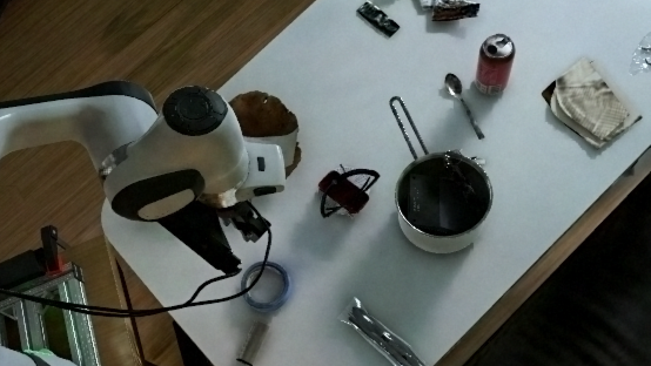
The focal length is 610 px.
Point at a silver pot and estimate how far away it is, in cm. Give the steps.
Location: (435, 243)
Opposite edges: (399, 176), (483, 170)
Size in pixels = √((483 − 399)² + (176 − 170)²) = 84 px
Real size ≈ 14.8 cm
Distance = focal length × real size ÷ size in pixels = 610 × 14.8 ÷ 84 = 107.5 cm
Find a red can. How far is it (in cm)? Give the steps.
Location: (490, 75)
Opposite edges: (489, 93), (501, 34)
Size in pixels = √((501 − 489)² + (93 − 34)²) = 60 px
Real size ≈ 12.2 cm
Distance = focal length × real size ÷ size in pixels = 610 × 12.2 ÷ 60 = 124.0 cm
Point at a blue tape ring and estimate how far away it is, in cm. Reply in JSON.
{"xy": [288, 286], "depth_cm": 117.7}
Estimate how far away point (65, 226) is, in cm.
223.1
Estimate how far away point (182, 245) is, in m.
1.284
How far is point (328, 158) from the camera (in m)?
1.285
